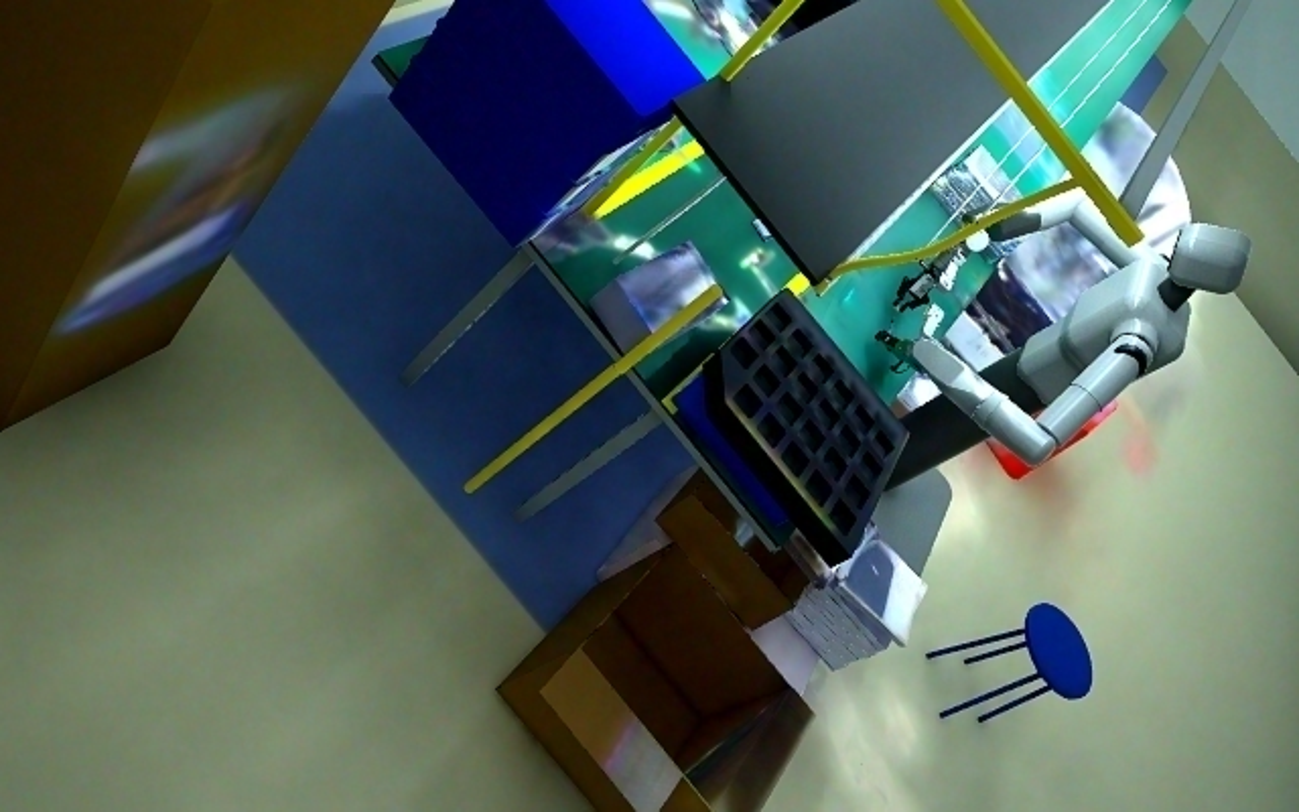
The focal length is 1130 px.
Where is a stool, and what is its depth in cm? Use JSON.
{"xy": [1044, 634], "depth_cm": 320.4}
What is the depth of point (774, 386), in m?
2.34
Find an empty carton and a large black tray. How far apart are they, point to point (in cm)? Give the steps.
Empty carton: at (701, 685), depth ~ 276.9 cm
Large black tray: at (762, 368), depth ~ 233.5 cm
Offset in the image plane ~ 76.8 cm
Depth offset = 276.9 - 233.5 = 43.4 cm
Total distance = sqrt(offset in the image plane**2 + depth offset**2) = sqrt(76.8**2 + 43.4**2) = 88.2 cm
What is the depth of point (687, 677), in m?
2.78
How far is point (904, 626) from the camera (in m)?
2.70
